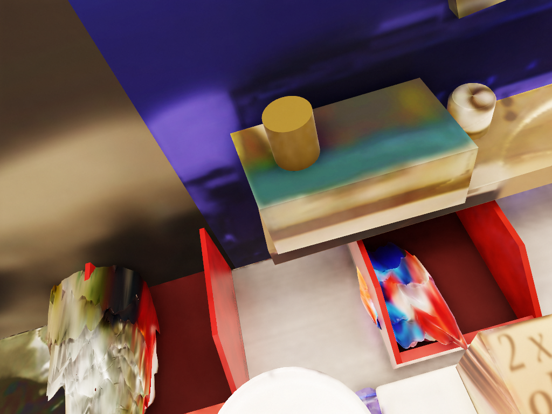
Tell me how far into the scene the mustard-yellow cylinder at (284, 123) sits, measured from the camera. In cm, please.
21.4 cm
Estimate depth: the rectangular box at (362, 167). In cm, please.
22.6 cm
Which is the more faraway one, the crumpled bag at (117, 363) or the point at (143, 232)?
the point at (143, 232)
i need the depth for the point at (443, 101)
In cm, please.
28.7 cm
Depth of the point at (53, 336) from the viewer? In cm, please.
29.0 cm
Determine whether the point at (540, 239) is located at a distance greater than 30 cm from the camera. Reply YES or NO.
YES
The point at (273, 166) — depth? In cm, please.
24.0 cm
